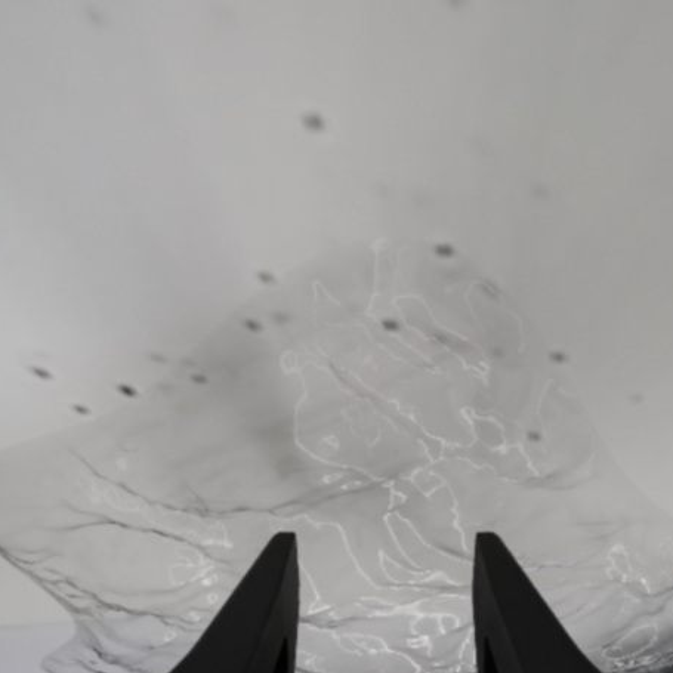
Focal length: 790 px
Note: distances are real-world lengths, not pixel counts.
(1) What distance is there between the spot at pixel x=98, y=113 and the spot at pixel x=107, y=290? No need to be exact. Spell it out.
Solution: one inch
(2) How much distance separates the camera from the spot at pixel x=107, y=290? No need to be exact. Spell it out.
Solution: four inches
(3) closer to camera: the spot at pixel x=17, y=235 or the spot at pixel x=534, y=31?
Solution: the spot at pixel x=534, y=31
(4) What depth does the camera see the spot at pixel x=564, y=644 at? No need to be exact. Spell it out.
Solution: four inches
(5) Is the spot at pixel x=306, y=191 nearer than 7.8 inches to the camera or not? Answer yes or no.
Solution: yes
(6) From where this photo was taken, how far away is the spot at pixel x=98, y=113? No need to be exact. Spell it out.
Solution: three inches
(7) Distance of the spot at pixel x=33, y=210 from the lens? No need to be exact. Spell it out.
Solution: three inches
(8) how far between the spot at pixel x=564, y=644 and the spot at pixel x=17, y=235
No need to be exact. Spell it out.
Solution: three inches
